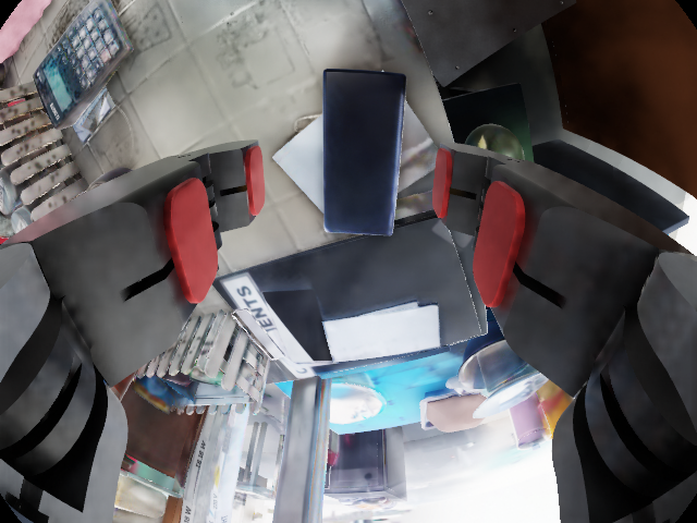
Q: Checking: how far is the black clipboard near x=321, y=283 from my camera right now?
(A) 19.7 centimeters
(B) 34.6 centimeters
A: B
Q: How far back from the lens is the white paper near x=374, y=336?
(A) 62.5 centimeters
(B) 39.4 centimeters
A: B
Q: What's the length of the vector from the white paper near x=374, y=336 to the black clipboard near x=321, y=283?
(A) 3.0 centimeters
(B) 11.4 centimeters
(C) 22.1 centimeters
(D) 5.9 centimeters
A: B
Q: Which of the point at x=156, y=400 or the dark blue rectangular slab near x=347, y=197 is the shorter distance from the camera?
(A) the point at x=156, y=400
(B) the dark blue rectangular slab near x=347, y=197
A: B
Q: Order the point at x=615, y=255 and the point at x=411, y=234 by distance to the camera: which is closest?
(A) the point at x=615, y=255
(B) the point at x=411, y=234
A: A
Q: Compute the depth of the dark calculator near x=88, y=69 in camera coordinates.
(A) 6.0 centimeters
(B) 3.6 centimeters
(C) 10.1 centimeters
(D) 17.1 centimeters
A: D
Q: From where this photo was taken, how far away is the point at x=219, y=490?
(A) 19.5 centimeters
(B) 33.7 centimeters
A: B
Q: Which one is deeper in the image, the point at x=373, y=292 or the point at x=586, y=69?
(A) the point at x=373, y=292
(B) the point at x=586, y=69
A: B
